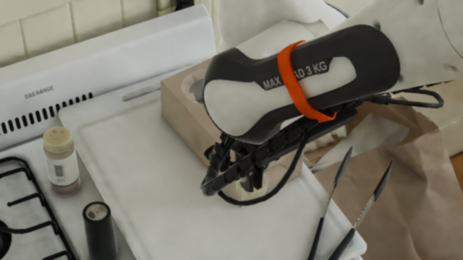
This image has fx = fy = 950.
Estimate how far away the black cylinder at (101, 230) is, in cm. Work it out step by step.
Physical span ~ 3.9 cm
Opposite edges: (85, 233), (114, 229)
Span in pixels = sqrt((114 - 85)**2 + (233 - 229)**2) = 29 px
Distance = focal length * physical span / span in pixels = 950 * 3.9 / 29 = 127.8 cm
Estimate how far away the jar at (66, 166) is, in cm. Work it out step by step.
Physical span ~ 4.5 cm
Opposite edges: (47, 170), (78, 165)
Span in pixels = sqrt((78 - 47)**2 + (170 - 165)**2) = 31 px
Distance = focal length * physical span / span in pixels = 950 * 4.5 / 31 = 137.9 cm
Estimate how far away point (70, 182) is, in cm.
139.0
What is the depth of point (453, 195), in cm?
158.6
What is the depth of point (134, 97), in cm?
153.8
